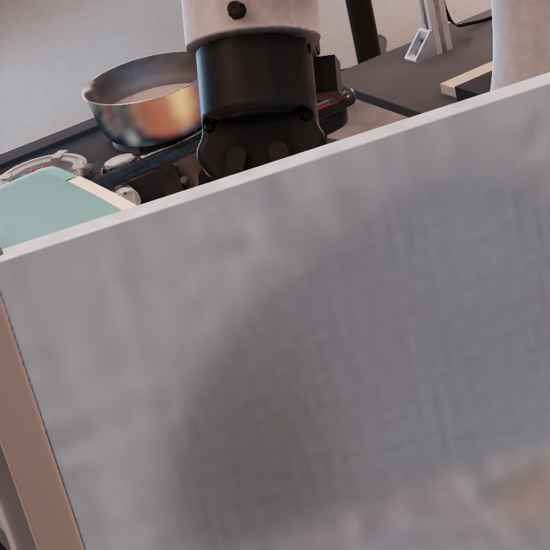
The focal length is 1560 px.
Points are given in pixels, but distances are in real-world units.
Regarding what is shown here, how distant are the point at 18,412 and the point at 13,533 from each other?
176mm

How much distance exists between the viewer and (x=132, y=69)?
1.402 m

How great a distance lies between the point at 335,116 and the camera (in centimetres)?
140.4

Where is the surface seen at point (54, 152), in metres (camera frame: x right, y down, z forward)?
(-0.198, -0.109, 1.396)

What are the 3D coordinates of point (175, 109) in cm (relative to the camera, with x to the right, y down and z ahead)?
(-8.4, -14.0, 131.2)

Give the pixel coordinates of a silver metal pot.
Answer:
[152,89]

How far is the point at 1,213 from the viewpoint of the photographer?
988 millimetres

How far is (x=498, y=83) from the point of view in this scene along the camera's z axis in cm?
131.5

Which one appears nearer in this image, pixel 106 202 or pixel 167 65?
pixel 106 202

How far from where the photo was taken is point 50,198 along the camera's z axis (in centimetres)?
99.4

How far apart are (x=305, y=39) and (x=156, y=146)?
1.239 feet

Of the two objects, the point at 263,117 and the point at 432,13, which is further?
the point at 432,13

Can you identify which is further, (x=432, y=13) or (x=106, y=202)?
(x=432, y=13)

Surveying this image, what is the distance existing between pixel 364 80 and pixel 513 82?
26.4 cm

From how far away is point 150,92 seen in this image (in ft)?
4.629

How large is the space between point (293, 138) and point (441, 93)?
0.497 m

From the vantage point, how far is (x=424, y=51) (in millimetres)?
1543

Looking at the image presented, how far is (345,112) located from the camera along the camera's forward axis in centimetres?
141.6
